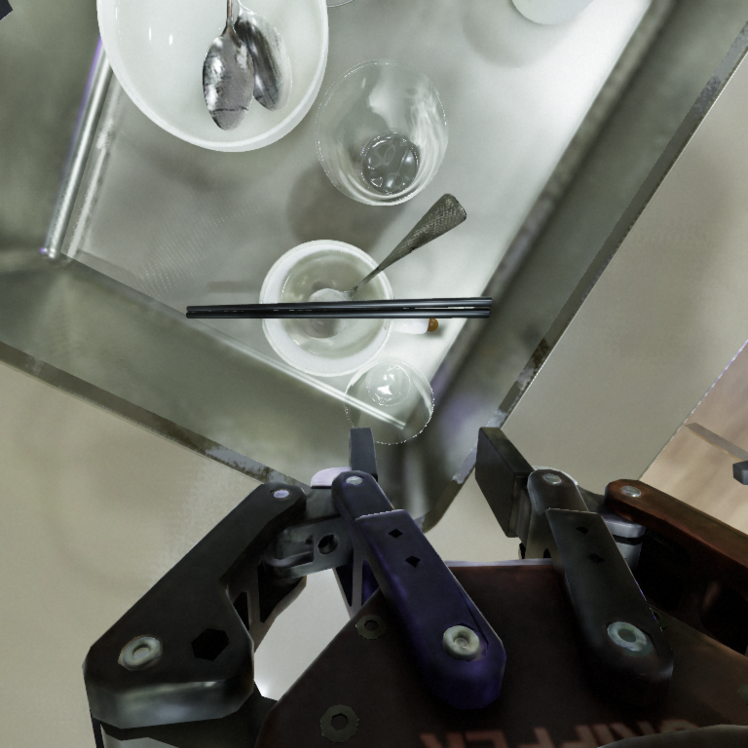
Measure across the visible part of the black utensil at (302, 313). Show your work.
True size ~ 24.1 cm
Endpoints: (186, 313), (490, 313)
Size in the image = 490 - 186 = 304 px
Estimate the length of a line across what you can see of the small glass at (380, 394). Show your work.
True size ~ 7.6 cm
Endpoints: (353, 375), (425, 426)
Size in the image = sqrt((425 - 353)**2 + (426 - 375)**2) = 88 px
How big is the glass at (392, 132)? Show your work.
True size ~ 8.7 cm
Endpoints: (315, 132), (447, 132)
Size in the image = 447 - 315 = 132 px
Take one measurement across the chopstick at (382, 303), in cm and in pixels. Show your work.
True size ~ 24.1 cm
Endpoints: (186, 308), (492, 301)
Size in the image = sqrt((492 - 186)**2 + (308 - 301)**2) = 306 px
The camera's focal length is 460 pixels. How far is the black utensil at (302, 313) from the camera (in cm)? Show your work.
Depth = focal length * true size / size in the image = 460 * 24.1 / 304 = 36.5 cm
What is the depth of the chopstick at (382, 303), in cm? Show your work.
Depth = focal length * true size / size in the image = 460 * 24.1 / 306 = 36.2 cm
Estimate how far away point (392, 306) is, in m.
0.359
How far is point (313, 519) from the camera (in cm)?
11.2
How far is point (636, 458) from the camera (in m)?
0.280
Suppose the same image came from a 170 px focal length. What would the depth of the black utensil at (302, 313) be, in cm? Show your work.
Depth = focal length * true size / size in the image = 170 * 24.1 / 304 = 13.5 cm
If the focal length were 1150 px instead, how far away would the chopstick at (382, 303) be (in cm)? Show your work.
Depth = focal length * true size / size in the image = 1150 * 24.1 / 306 = 90.6 cm
